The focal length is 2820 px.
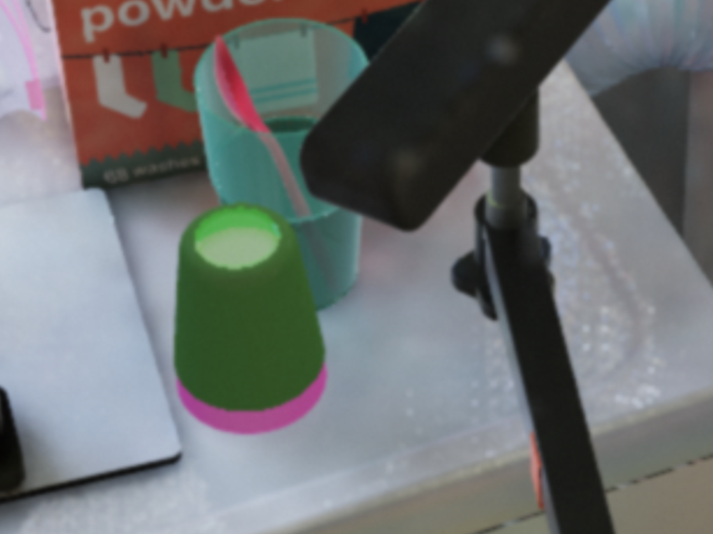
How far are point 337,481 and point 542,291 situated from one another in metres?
0.397

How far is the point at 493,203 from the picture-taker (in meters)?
1.032

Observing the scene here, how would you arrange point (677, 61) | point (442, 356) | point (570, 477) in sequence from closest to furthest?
point (570, 477) → point (442, 356) → point (677, 61)

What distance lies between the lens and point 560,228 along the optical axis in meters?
1.515

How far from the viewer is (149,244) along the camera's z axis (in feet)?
4.988

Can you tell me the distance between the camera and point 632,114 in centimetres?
193.6

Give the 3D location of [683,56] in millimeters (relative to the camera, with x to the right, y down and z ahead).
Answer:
(197, -126, 1692)

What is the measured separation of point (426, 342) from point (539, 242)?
0.431 metres

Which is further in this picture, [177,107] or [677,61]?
[677,61]

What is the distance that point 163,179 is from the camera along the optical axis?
5.102 ft

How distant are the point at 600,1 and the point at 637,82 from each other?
36.68 inches

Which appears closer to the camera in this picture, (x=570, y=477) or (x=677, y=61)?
(x=570, y=477)

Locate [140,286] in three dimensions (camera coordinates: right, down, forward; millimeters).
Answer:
(-114, 10, 1499)

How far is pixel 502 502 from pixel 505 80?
509 millimetres

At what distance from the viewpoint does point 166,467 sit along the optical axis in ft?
4.627

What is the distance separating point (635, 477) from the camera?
1.449 metres

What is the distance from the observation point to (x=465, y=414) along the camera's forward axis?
1426 mm
